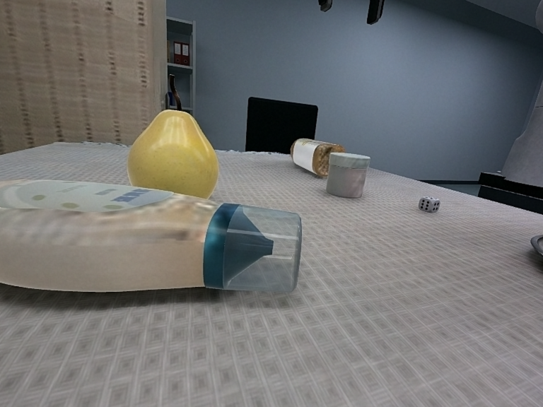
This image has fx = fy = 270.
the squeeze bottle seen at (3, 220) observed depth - 10.9cm.
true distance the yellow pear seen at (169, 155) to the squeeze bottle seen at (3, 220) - 11.0cm.
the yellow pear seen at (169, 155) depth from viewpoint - 20.7cm.
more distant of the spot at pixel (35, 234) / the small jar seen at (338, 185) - The small jar seen at (338, 185).
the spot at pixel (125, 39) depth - 65.3cm.
